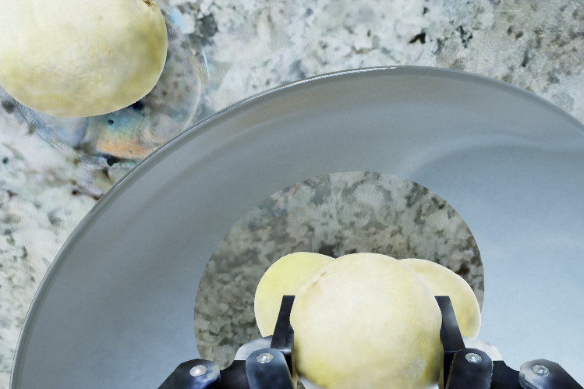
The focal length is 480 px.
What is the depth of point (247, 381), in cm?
14.6
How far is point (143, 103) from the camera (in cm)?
24.2
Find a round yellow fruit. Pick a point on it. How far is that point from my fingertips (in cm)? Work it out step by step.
Where the fingertips would meet: at (365, 312), depth: about 19.7 cm
Round yellow fruit: at (367, 368), depth: about 15.0 cm
Forward = object depth - fingertip depth = 15.0 - 19.7 = -4.7 cm
Right of the fingertips: about 0.0 cm
Down from the fingertips: about 0.8 cm
Total distance = sqrt(forward^2 + right^2 + down^2) = sqrt((-4.7)^2 + 0.0^2 + 0.8^2) = 4.8 cm
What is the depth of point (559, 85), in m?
0.293
